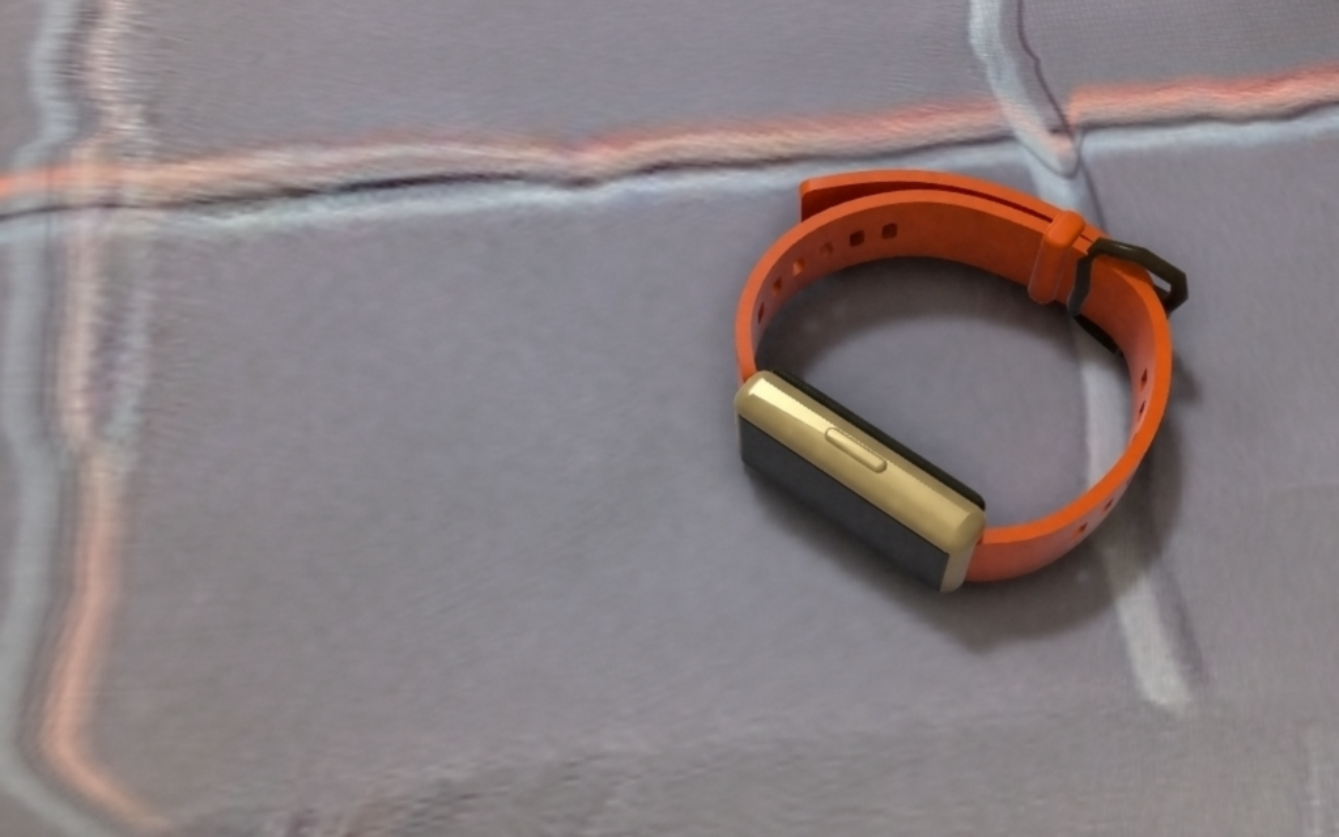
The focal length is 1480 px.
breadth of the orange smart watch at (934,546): 68 mm
